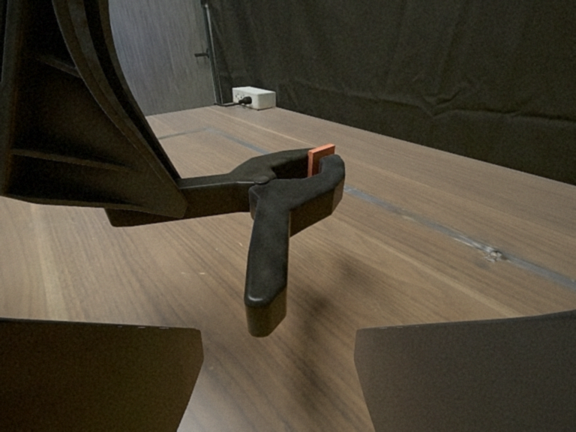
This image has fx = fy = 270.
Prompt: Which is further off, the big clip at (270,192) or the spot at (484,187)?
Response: spot at (484,187)

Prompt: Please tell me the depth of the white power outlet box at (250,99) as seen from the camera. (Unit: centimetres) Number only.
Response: 81

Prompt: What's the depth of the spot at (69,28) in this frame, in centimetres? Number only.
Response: 10

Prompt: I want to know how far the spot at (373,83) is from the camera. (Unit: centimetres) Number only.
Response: 59

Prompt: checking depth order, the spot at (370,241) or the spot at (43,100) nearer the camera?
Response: spot at (43,100)

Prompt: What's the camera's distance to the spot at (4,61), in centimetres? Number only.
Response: 9

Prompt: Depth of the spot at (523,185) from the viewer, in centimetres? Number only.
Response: 41

